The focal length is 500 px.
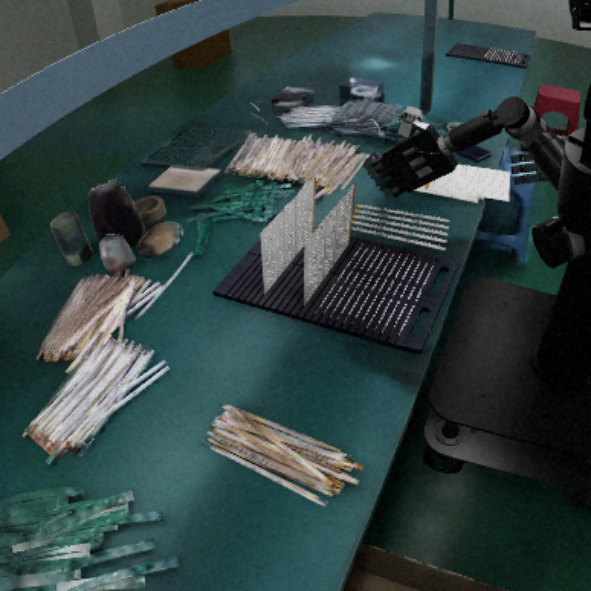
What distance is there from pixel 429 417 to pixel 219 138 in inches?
45.43

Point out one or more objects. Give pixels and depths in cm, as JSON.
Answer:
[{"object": "green strips", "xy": [37, 539], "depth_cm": 67.7}, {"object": "black slotted tray", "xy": [275, 300], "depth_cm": 102.5}]

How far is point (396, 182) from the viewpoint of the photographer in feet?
3.36

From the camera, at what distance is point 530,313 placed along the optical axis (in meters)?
1.37

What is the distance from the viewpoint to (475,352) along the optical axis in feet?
4.24

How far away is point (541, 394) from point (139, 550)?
1.02 m

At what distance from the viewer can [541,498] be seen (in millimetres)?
1323

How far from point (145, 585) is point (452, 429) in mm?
947

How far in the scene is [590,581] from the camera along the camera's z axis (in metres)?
1.09

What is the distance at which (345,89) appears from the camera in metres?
1.75

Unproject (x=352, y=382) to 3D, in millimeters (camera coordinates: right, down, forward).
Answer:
(98, 152, 858)

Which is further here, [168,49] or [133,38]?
[168,49]

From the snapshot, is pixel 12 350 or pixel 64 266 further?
pixel 64 266

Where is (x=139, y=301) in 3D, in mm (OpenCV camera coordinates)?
(-354, 9, 1095)

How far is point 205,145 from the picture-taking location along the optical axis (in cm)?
164.2

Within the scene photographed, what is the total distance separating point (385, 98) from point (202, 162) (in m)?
0.79

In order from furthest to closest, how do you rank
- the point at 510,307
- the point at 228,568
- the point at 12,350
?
the point at 510,307 > the point at 12,350 > the point at 228,568

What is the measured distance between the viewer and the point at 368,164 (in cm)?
104.3
